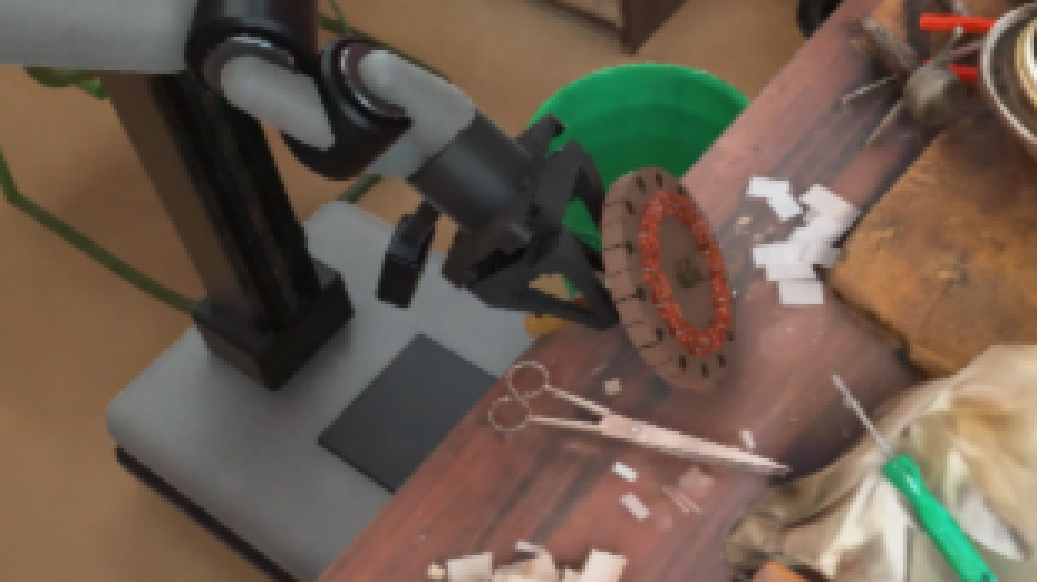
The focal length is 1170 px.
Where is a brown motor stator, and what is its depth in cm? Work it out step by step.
Position in the image: (660, 296)
Edge pixels: (618, 180), (719, 381)
Size in the image = √((719 − 618)² + (381 − 180)²) = 225 px
True size ≈ 13.1 cm
Depth = focal length × true size / size in the image = 1170 × 13.1 / 225 = 68.1 cm
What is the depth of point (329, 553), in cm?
135.8
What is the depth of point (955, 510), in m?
0.593
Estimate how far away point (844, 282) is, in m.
0.736
